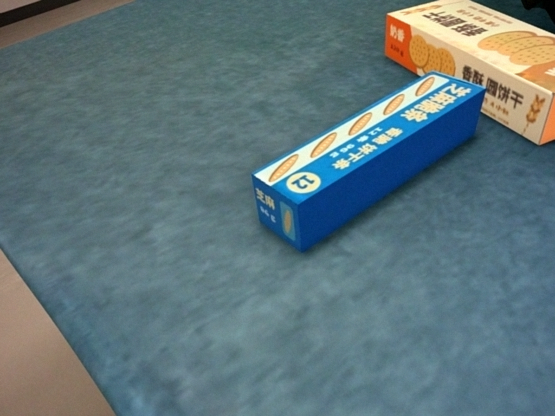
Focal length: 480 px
Quick one: depth of the blue biscuit box @ (298,208), in millimeters? Just the number.
311
Does the blue biscuit box @ (298,208) stretch wider than 90 millimetres?
No
